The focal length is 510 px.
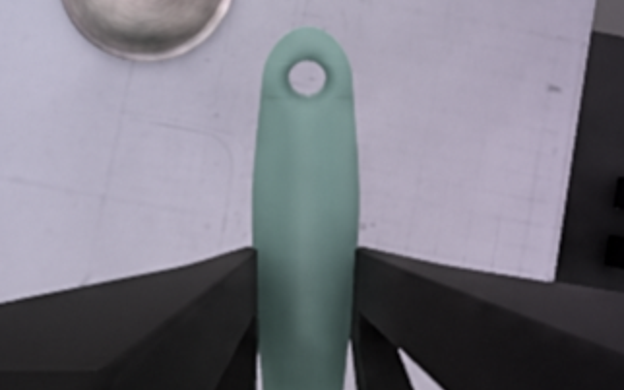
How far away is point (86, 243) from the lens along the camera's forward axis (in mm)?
409

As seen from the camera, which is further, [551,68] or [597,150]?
[597,150]

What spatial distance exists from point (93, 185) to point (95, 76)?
0.09 metres

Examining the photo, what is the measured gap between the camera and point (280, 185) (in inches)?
3.27

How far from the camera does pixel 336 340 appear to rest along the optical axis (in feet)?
0.31

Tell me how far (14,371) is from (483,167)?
1.441ft

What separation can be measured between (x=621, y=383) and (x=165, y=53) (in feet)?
1.40

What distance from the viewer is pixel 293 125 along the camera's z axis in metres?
0.08

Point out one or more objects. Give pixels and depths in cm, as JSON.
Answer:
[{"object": "green handled cream spatula", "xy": [305, 259], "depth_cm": 8.7}]

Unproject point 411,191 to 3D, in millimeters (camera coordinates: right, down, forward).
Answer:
(81, -4, 427)

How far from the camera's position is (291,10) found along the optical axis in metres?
0.42

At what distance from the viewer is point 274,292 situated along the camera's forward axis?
90 millimetres

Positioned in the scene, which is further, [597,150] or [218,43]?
[597,150]

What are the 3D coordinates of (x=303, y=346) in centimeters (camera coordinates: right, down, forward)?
(-0.2, 2.7, 9.3)

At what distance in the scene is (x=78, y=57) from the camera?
40.6 centimetres

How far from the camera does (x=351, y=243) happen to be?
0.09 m

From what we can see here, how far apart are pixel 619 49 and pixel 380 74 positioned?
0.64 meters

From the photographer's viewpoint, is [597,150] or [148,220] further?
[597,150]
